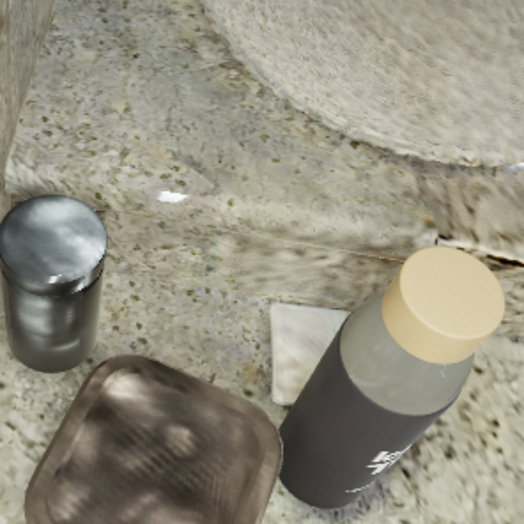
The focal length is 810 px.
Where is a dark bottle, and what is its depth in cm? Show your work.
Pixel: (335, 413)
Edge pixels: (313, 373), (410, 444)
Span in pixels = sqrt((410 - 313)^2 + (444 - 373)^2) = 120 px
Real span: about 6.5 cm
Depth = focal length * real span / span in pixels = 810 * 6.5 / 120 = 43.9 cm
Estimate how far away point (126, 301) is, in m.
0.62
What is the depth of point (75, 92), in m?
0.58
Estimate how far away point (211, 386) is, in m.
0.51
